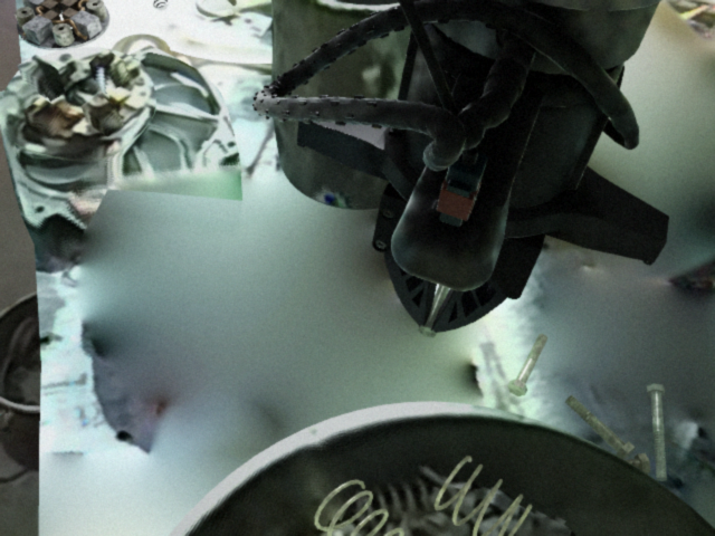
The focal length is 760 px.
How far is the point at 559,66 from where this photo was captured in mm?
219

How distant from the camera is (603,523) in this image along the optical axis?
307 mm

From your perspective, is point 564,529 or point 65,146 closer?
point 564,529

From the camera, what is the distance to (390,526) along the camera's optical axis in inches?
11.88

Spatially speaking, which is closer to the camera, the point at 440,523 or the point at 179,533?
the point at 179,533

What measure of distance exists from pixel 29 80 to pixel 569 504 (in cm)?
36.2

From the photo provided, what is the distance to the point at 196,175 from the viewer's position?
424 millimetres

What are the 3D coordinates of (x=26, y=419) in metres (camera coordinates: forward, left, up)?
(1.082, 0.474, -0.217)

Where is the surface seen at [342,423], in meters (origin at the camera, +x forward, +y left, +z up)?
(0.295, 0.006, -0.061)

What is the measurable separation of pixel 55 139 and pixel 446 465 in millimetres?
273

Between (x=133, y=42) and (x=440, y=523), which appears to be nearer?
(x=440, y=523)

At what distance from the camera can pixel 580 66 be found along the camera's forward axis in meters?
0.216

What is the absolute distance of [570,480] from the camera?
30.6 centimetres

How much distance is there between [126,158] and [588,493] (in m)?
0.290

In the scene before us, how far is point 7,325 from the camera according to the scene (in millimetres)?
1157

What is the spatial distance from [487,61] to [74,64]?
30.4 centimetres

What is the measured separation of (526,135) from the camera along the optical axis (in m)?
0.229
